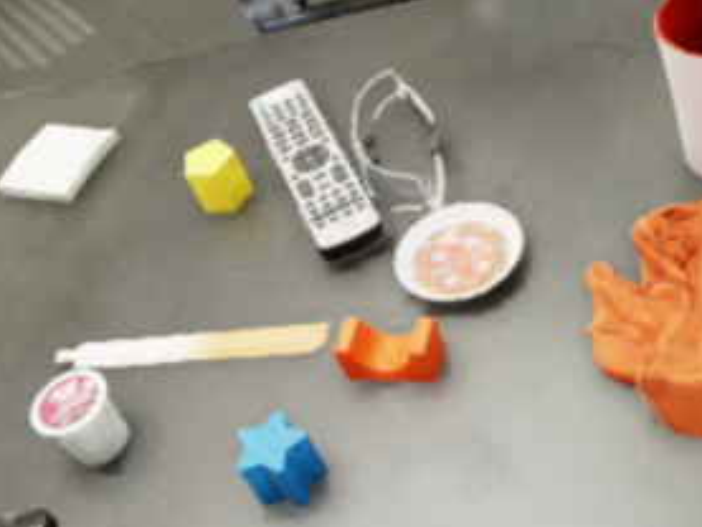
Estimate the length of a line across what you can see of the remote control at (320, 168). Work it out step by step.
Real size ≈ 4.9 cm
Opposite edges: (286, 186), (346, 156)
Size in pixels = √((346 - 286)² + (186 - 156)²) = 67 px
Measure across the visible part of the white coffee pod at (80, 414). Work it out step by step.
Real size ≈ 6.3 cm
Opposite edges: (48, 382), (118, 453)
Size in pixels = √((118 - 48)² + (453 - 382)²) = 100 px
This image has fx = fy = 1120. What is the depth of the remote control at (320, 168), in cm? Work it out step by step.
Depth = focal length · real size / size in pixels = 1120 · 4.9 / 67 = 81.9 cm
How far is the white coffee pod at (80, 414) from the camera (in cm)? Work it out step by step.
Depth = focal length · real size / size in pixels = 1120 · 6.3 / 100 = 70.6 cm
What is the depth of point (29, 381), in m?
0.789
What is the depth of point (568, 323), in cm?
69.2
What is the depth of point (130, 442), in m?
0.726
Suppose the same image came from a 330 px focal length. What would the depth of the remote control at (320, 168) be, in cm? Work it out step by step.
Depth = focal length · real size / size in pixels = 330 · 4.9 / 67 = 24.1 cm
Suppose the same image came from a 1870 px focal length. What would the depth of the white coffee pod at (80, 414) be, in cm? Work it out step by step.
Depth = focal length · real size / size in pixels = 1870 · 6.3 / 100 = 117.8 cm
